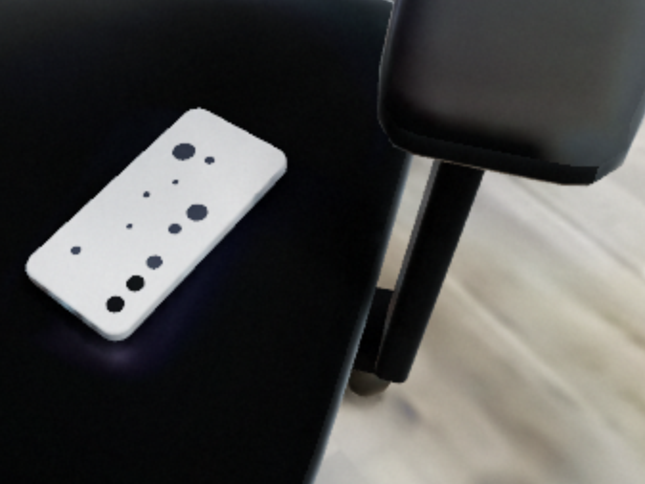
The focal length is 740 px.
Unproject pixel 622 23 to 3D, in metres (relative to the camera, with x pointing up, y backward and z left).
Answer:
(0.071, -0.266, -0.095)

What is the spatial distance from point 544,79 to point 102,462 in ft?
0.870

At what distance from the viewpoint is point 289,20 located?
557 mm

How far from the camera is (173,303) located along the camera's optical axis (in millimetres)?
415

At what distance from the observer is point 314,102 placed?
1.665 feet

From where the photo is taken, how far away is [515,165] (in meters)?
0.251

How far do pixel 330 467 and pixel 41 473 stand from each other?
498 millimetres

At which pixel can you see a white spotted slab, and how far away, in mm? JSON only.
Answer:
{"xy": [136, 217], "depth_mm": 432}

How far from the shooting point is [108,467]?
35.9 centimetres

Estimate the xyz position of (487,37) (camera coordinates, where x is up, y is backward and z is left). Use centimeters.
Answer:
(6.8, -26.3, -5.2)

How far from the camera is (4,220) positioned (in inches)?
17.34

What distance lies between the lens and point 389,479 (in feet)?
2.667

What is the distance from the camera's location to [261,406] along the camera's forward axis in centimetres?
38.1
